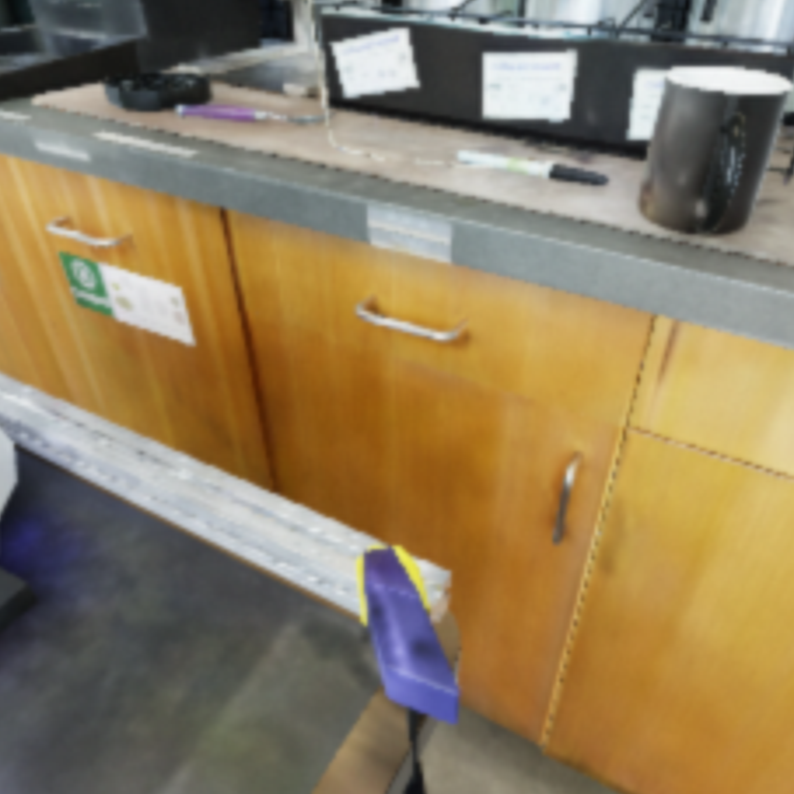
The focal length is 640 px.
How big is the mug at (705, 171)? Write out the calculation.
Real size: about 12.8 cm
Edge pixels: (690, 234), (732, 67)
Size in pixels = sqrt((732 - 690)^2 + (234 - 67)^2) = 172 px
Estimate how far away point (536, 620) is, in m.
0.749
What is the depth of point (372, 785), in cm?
24.0
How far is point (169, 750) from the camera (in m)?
0.247
